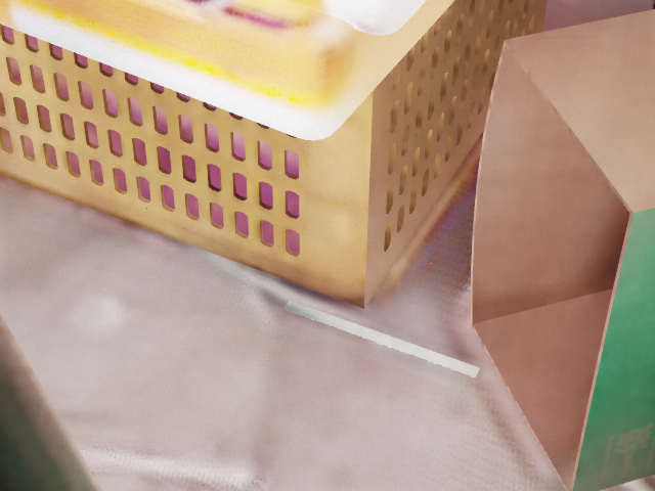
Q: Which one is farther, camera-wise: point (x=43, y=3) or point (x=419, y=104)?
A: Point (x=419, y=104)
Q: Tell which is farther away: point (x=500, y=150) or point (x=48, y=151).
A: Point (x=48, y=151)
Q: Which one is less deep in the scene, point (x=125, y=141) or point (x=607, y=431)?
A: Point (x=607, y=431)
Q: i need the depth for point (x=42, y=86)
Answer in centimetres. Round it. Say it as you would aloud.
A: One hundred twenty-three centimetres
